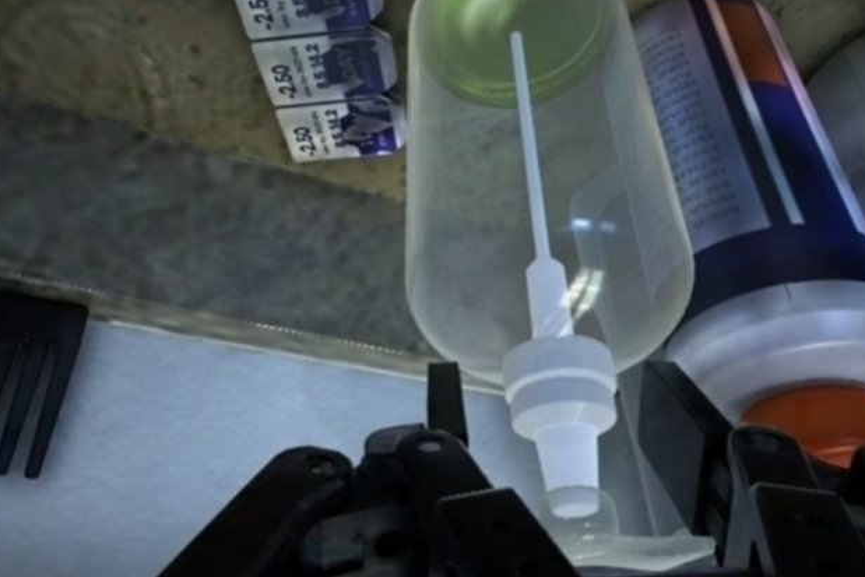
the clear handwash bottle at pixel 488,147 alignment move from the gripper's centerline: left: 13 millimetres; up: 57 millimetres
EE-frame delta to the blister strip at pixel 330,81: left: 60 millimetres; up: 72 millimetres; forward: 107 millimetres
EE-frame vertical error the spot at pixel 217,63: up: 78 millimetres
